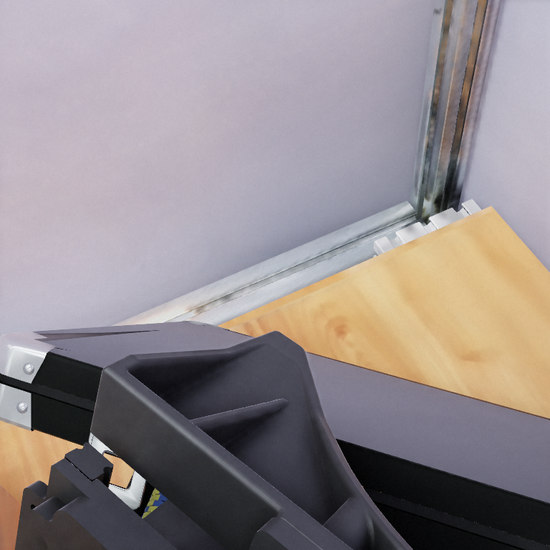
In this picture, how far from the camera is point (x=393, y=157)?
(A) 2309 millimeters
(B) 591 millimeters
(C) 1168 millimeters
(B) 591 millimeters

How far off is point (x=185, y=203) from whoever took this picture?
(A) 246 millimeters
(B) 524 millimeters
(C) 54 millimeters
(D) 115 millimeters
(B) 524 millimeters

Which one is more in the foreground, point (x=358, y=157) or point (x=238, y=354)?
(A) point (x=238, y=354)
(B) point (x=358, y=157)
(A) point (x=238, y=354)

